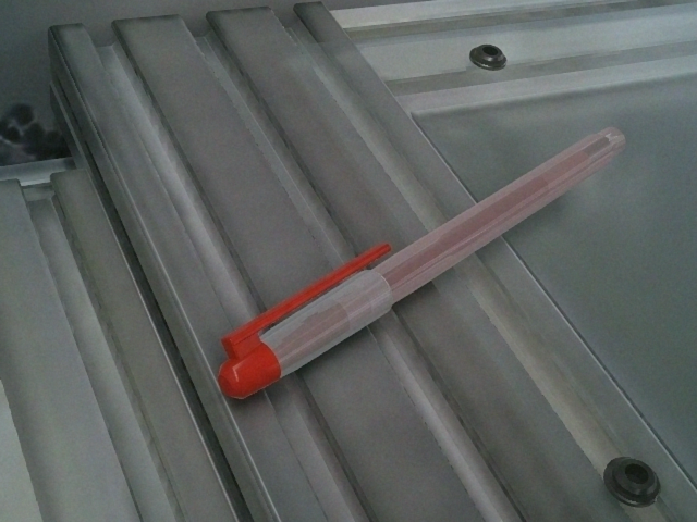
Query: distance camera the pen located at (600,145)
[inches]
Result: 11.3
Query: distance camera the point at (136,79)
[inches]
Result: 12.3
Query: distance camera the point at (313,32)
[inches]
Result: 13.2
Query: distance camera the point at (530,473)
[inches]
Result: 8.8
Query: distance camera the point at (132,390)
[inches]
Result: 9.9
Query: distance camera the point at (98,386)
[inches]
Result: 10.0
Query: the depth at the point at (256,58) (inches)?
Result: 12.5
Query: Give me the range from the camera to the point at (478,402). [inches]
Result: 9.2
